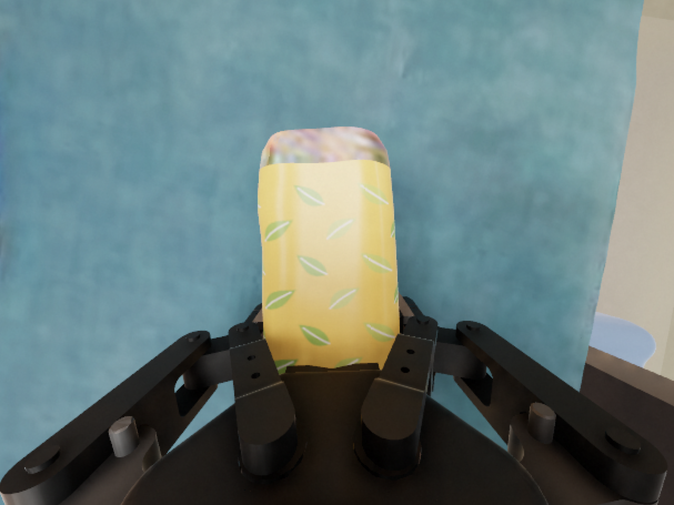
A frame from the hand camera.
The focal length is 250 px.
I'm trying to figure out if the spot at column 533, row 405 or the spot at column 470, row 351 is closer to the camera. Which?
Answer:
the spot at column 533, row 405
Is the spot at column 98, row 464 more in the foreground than the spot at column 297, row 160? Write 1 for yes and 0 for no.
Answer:
1
What's the straight distance from the spot at column 533, row 405 over to the spot at column 318, row 145?
Answer:
104 millimeters
Depth reading at the spot at column 309, row 273?
Answer:
98 millimeters
